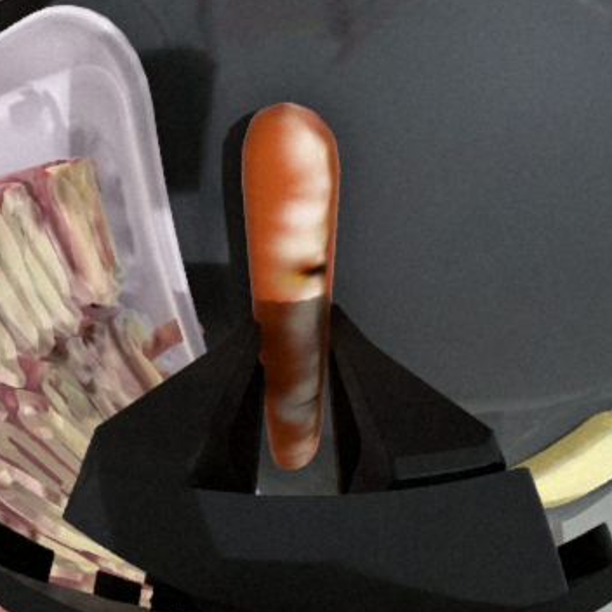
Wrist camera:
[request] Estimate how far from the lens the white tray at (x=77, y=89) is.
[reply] The camera is separated from the white tray at (x=77, y=89) by 8.1 centimetres.
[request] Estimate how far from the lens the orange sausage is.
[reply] The camera is separated from the orange sausage by 8.8 centimetres.
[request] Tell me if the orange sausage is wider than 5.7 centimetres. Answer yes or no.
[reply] No
